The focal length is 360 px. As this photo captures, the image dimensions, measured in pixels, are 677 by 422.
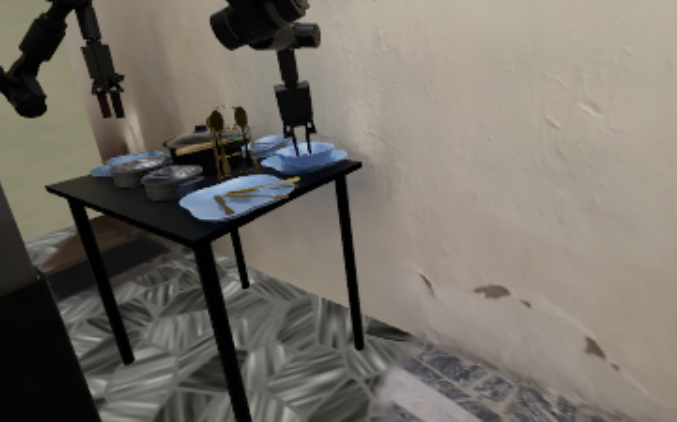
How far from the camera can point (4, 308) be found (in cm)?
65.5

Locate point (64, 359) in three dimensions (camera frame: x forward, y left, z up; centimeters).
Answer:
(74.0, 47.8, -23.4)

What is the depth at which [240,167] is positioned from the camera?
127.5 centimetres

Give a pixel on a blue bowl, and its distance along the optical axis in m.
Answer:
(319, 149), 1.244 m

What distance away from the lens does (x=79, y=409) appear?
2.568 feet

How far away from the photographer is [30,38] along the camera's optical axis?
102.1 cm

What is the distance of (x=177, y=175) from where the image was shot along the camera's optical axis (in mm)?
1027

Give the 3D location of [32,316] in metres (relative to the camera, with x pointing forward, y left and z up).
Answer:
(0.686, 0.500, -0.148)

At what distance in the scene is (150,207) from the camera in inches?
39.89

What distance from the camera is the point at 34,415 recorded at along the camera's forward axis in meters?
0.729

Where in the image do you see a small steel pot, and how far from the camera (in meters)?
(171, 192), 1.024 meters

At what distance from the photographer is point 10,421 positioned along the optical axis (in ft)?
2.311
